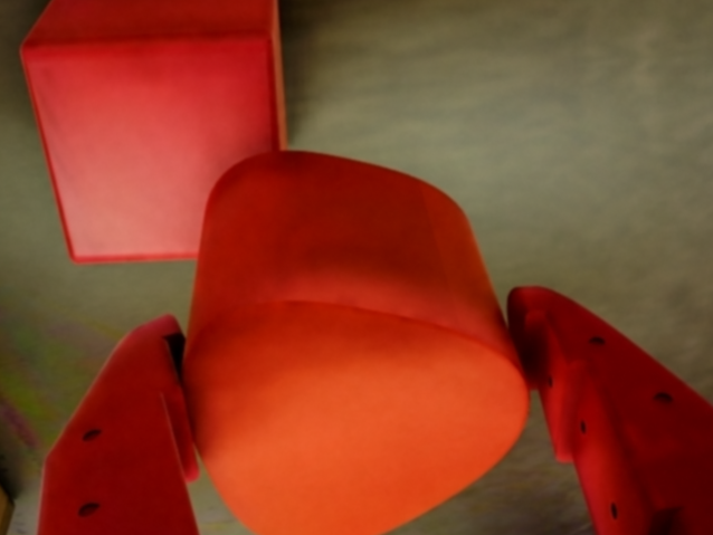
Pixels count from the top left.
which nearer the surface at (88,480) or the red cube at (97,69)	surface at (88,480)
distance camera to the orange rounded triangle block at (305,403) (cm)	9.3
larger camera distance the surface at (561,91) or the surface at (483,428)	surface at (561,91)
